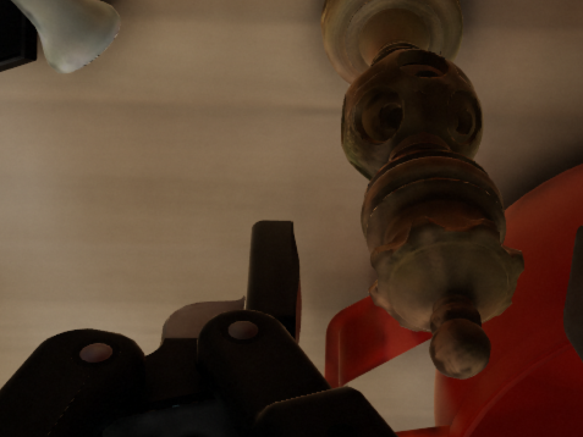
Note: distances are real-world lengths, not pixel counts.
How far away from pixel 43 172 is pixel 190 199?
1.75 inches

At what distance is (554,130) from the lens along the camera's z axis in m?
0.267

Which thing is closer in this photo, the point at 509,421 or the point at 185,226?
the point at 185,226

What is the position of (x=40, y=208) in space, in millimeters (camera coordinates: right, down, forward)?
(-77, -3, 285)

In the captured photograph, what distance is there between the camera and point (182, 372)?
0.394 feet

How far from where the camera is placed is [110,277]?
0.302 m

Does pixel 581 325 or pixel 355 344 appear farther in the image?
pixel 355 344

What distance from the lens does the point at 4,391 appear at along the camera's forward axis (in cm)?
10.6

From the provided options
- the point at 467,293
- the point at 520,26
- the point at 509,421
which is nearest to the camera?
the point at 467,293

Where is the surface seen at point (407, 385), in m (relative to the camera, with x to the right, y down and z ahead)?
(0.042, 0.060, 0.332)

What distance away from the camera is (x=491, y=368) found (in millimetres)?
225

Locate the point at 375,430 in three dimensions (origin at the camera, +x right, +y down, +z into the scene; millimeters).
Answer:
(9, 21, 94)

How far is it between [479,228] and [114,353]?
72mm

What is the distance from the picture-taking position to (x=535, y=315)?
0.731ft

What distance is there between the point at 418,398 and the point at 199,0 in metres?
0.169

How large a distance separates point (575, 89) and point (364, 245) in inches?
3.12

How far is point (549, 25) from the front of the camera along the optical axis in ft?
0.812

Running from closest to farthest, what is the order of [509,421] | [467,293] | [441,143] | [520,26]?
[467,293], [441,143], [520,26], [509,421]

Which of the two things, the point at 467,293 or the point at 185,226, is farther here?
the point at 185,226

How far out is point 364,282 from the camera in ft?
0.994

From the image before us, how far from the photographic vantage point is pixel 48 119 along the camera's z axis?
0.873 ft

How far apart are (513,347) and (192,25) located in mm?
118

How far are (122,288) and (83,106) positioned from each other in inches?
2.73
